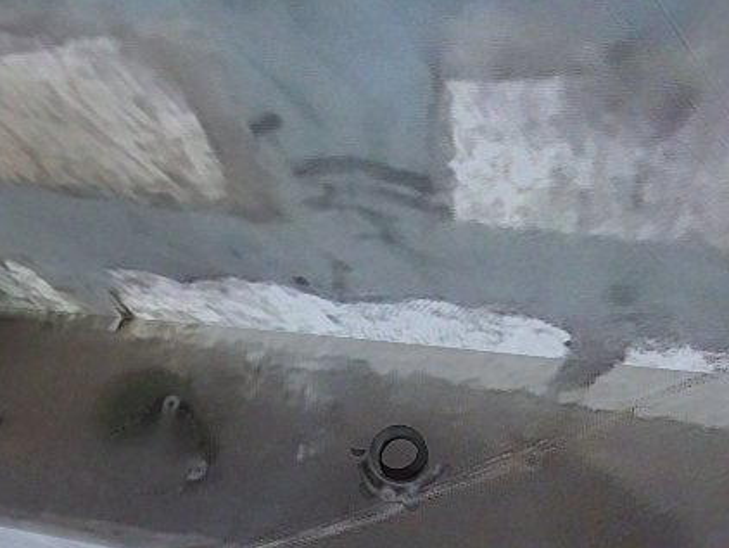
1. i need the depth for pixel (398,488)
558 millimetres
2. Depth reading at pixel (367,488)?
561 millimetres
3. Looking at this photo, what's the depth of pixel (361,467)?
576 millimetres
